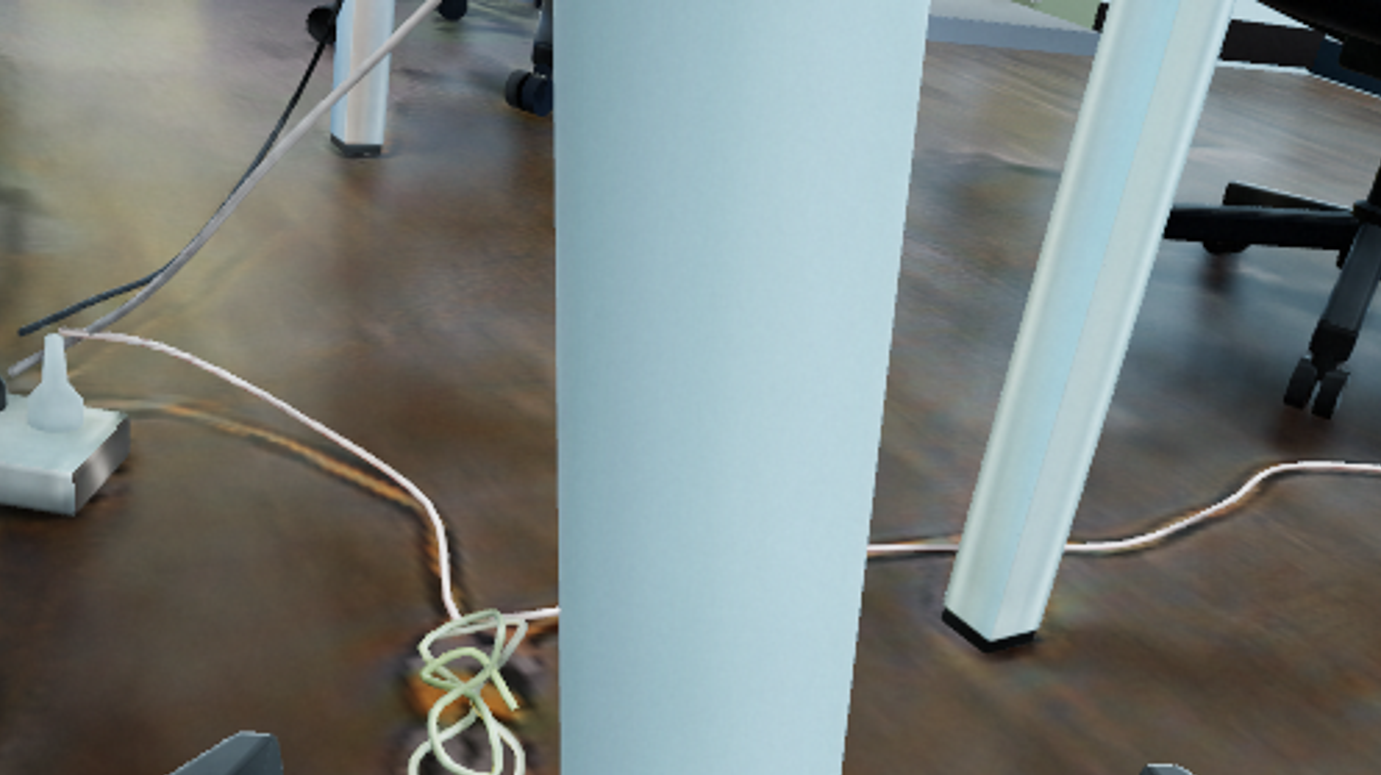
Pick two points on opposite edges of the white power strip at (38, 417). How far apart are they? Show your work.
Actual span ≈ 11.4 cm
Endpoints: (24, 508), (52, 334)
Apparent span = √((52 - 24)² + (508 - 334)²) = 176 px
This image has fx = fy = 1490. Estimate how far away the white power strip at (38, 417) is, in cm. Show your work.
Depth = focal length · actual span / apparent span = 1490 · 11.4 / 176 = 96.5 cm
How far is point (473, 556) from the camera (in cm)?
101.2
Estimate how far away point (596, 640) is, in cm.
7.9
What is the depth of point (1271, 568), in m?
1.243
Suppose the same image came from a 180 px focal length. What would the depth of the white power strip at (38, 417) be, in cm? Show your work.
Depth = focal length · actual span / apparent span = 180 · 11.4 / 176 = 11.7 cm
